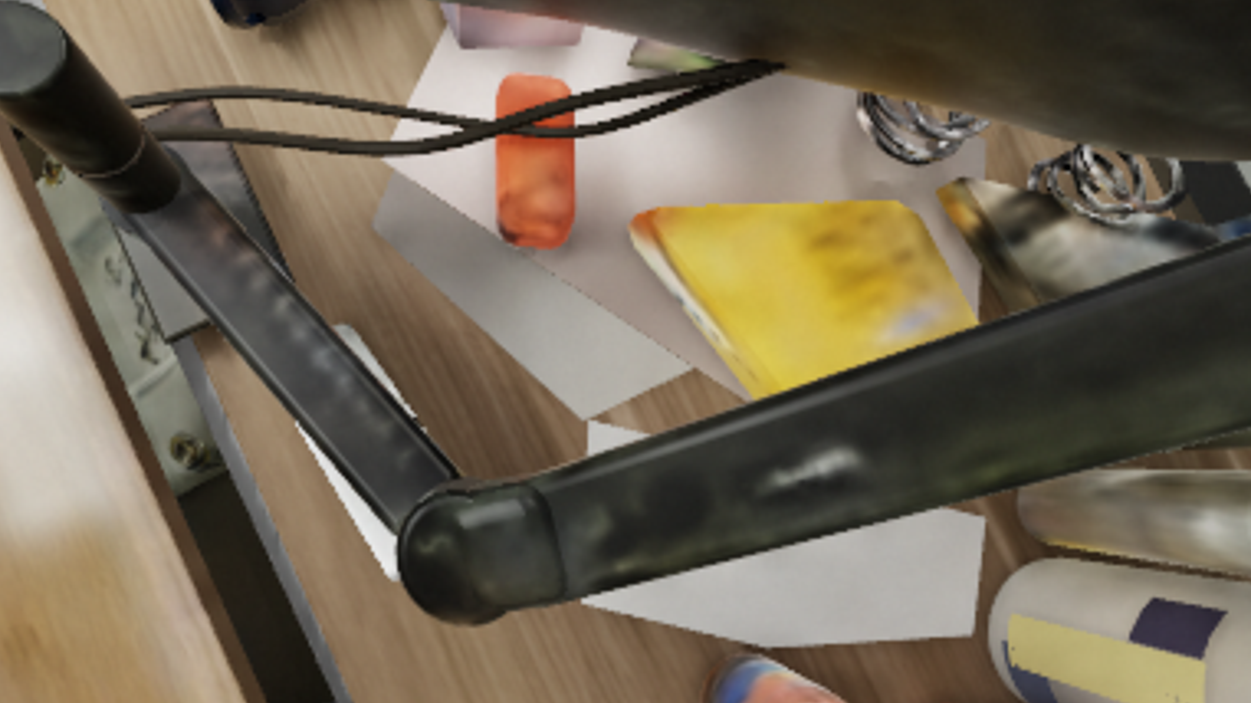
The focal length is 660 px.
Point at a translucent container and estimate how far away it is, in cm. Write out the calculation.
Position in the image: (1216, 517)
Endpoints: (1182, 564), (1192, 469)
Size in the image = sqrt((1192 - 1182)**2 + (564 - 469)**2) = 96 px
Real size ~ 5.3 cm
Depth = focal length * real size / size in the image = 660 * 5.3 / 96 = 36.4 cm
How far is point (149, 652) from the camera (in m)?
0.337
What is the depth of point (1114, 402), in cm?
17.0
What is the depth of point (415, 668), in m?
0.405
